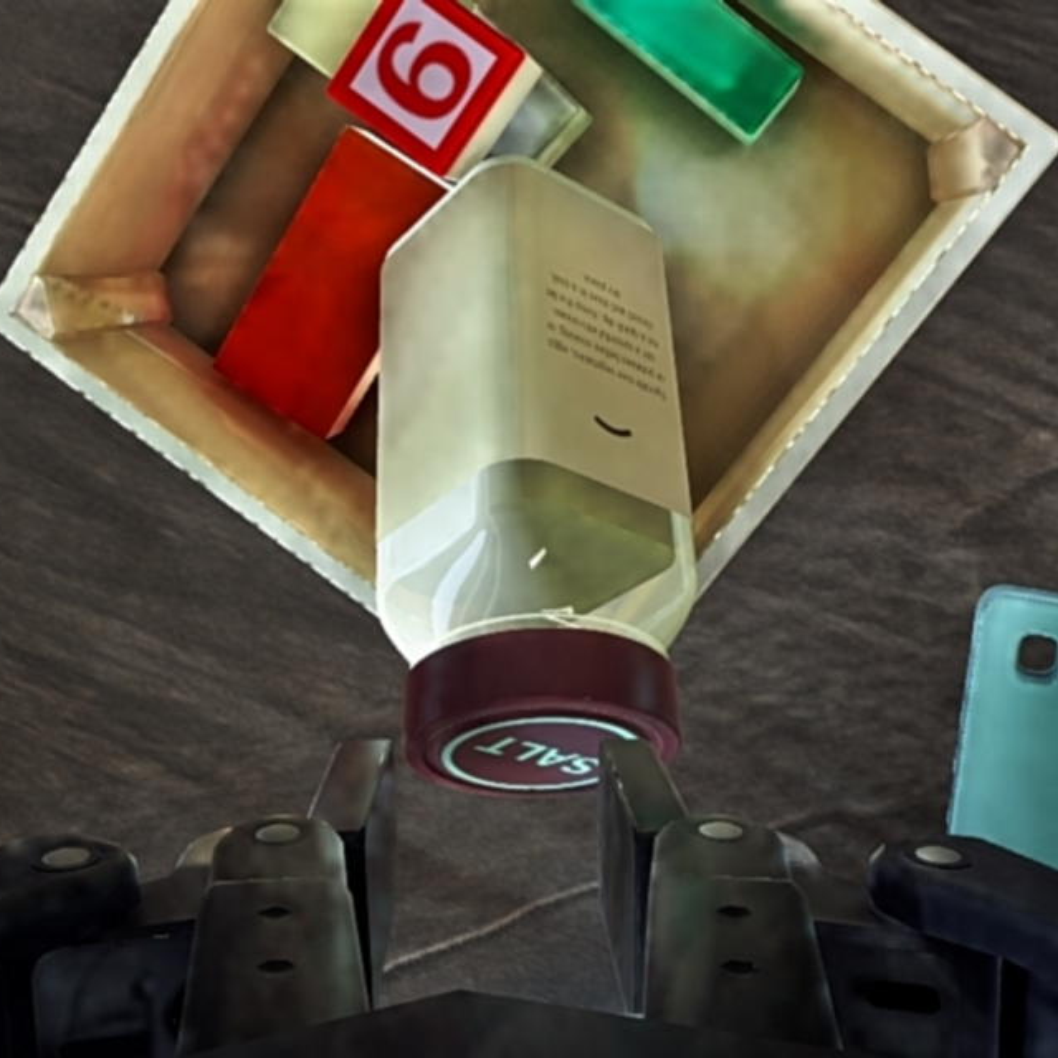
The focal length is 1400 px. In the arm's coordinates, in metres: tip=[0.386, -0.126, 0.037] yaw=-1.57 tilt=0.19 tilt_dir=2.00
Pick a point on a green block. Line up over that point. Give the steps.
Green block: pixel (759, 88)
Spot straight below the gripper: (529, 728)
Offset right in the picture ≈ 0.031 m
Offset up in the picture ≈ 0.098 m
Picture right, in the arm's axes = (cos(yaw), sin(yaw)) = (cos(-1.57), sin(-1.57)) = (0.001, -1.000)
Picture up, in the arm's axes = (-sin(yaw), cos(yaw)) = (1.000, 0.001)
Move = offset right × picture right + offset up × picture up = 0.031 × (0.001, -1.000) + 0.098 × (1.000, 0.001) = (0.098, -0.031) m
New position = tip + move = (0.386, -0.126) + (0.098, -0.031) = (0.484, -0.157) m
Distance to move = √(0.098² + (-0.031)²) = 0.103 m
Lined up already (within 0.02 m)? 0.103 ≥ 0.02, so no
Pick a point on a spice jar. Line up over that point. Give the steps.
Spice jar: pixel (516, 438)
Spot straight below the gripper: (529, 728)
Offset right in the picture ≈ -0.005 m
Offset up in the picture ≈ 0.041 m
Picture right, in the arm's axes = (cos(yaw), sin(yaw)) = (cos(-1.57), sin(-1.57)) = (0.001, -1.000)
Picture up, in the arm's axes = (-sin(yaw), cos(yaw)) = (1.000, 0.001)
Move = offset right × picture right + offset up × picture up = -0.005 × (0.001, -1.000) + 0.041 × (1.000, 0.001) = (0.041, 0.005) m
New position = tip + move = (0.386, -0.126) + (0.041, 0.005) = (0.427, -0.121) m
Distance to move = √(0.041² + 0.005²) = 0.041 m
Lined up already (within 0.02 m)? 0.041 ≥ 0.02, so no
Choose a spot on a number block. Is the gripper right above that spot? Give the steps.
Number block: pixel (430, 65)
Spot straight below the gripper: (529, 728)
Offset right in the picture ≈ -0.024 m
Offset up in the picture ≈ 0.100 m
Picture right, in the arm's axes = (cos(yaw), sin(yaw)) = (cos(-1.57), sin(-1.57)) = (0.001, -1.000)
Picture up, in the arm's axes = (-sin(yaw), cos(yaw)) = (1.000, 0.001)
Move = offset right × picture right + offset up × picture up = -0.024 × (0.001, -1.000) + 0.100 × (1.000, 0.001) = (0.100, 0.024) m
New position = tip + move = (0.386, -0.126) + (0.100, 0.024) = (0.486, -0.102) m
Distance to move = √(0.100² + 0.024²) = 0.103 m
Lined up (within 0.02 m)? 0.103 ≥ 0.02, so no
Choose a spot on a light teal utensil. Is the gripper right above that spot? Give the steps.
Light teal utensil: pixel (1017, 716)
Spot straight below the gripper: (529, 728)
Offset right in the picture ≈ 0.077 m
Offset up in the picture ≈ -0.006 m
Picture right, in the arm's axes = (cos(yaw), sin(yaw)) = (cos(-1.57), sin(-1.57)) = (0.001, -1.000)
Picture up, in the arm's axes = (-sin(yaw), cos(yaw)) = (1.000, 0.001)
Move = offset right × picture right + offset up × picture up = 0.077 × (0.001, -1.000) + (-0.006) × (1.000, 0.001) = (-0.006, -0.077) m
New position = tip + move = (0.386, -0.126) + (-0.006, -0.077) = (0.380, -0.203) m
Distance to move = √((-0.006)² + (-0.077)²) = 0.077 m
Lined up (within 0.02 m)? 0.077 ≥ 0.02, so no
